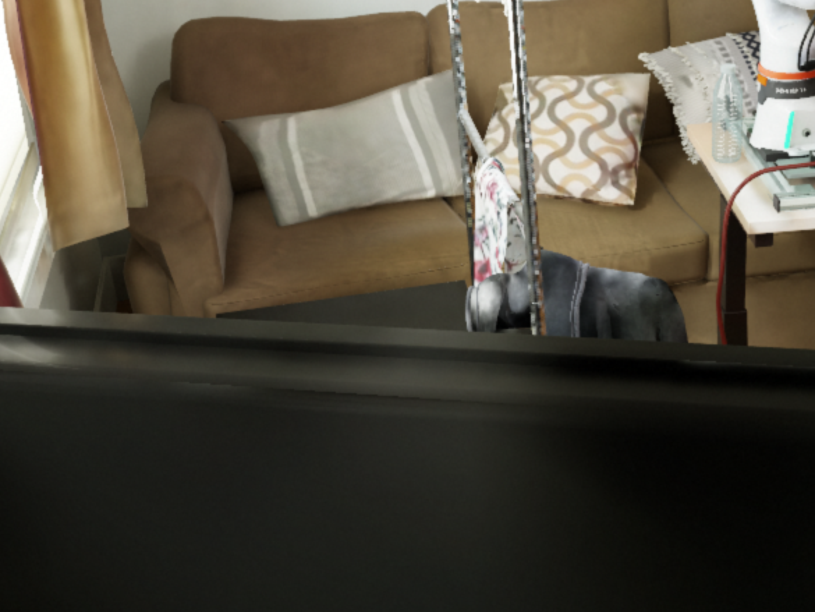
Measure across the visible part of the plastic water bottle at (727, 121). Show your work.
Actual span: about 18.1 cm
Endpoints: (727, 74), (727, 163)
Span in pixels = 163 - 74 = 89 px
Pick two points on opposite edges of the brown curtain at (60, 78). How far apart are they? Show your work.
Actual span: about 19.5 cm
Endpoints: (19, 87), (116, 67)
Span in pixels = sqrt((116 - 19)^2 + (87 - 67)^2) = 99 px
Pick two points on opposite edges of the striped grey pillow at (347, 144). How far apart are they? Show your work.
Actual span: about 28.5 cm
Endpoints: (339, 104), (362, 207)
Span in pixels = sqrt((362 - 339)^2 + (207 - 104)^2) = 106 px
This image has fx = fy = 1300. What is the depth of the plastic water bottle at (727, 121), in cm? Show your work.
Depth = focal length * actual span / span in pixels = 1300 * 18.1 / 89 = 264.4 cm
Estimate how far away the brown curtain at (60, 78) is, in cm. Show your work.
Depth = focal length * actual span / span in pixels = 1300 * 19.5 / 99 = 256.1 cm
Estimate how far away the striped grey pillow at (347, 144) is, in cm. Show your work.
Depth = focal length * actual span / span in pixels = 1300 * 28.5 / 106 = 349.5 cm
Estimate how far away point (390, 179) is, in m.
3.416
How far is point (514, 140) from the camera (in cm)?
337.1
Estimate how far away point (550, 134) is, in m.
3.374
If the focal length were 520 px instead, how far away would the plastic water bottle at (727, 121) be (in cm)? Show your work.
Depth = focal length * actual span / span in pixels = 520 * 18.1 / 89 = 105.8 cm
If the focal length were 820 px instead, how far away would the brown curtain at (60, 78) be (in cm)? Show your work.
Depth = focal length * actual span / span in pixels = 820 * 19.5 / 99 = 161.5 cm
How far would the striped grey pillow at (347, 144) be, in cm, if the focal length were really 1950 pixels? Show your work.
Depth = focal length * actual span / span in pixels = 1950 * 28.5 / 106 = 524.3 cm
